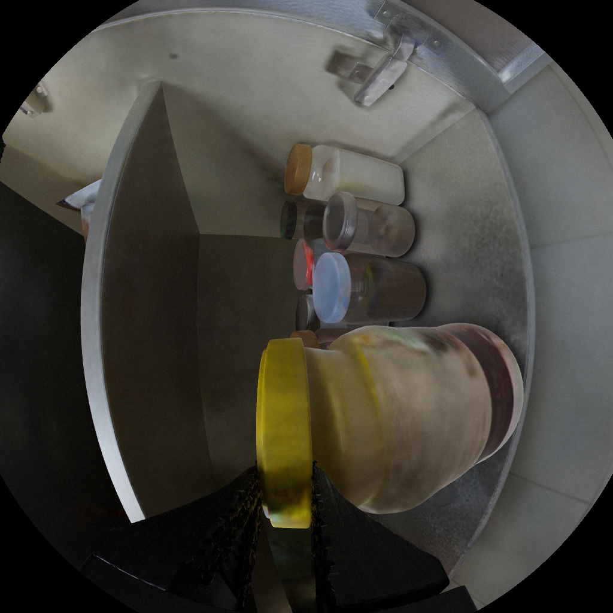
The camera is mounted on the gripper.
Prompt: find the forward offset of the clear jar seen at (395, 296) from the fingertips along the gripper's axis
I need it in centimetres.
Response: 13.7

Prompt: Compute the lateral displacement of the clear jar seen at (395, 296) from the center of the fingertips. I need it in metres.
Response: 0.096 to the right

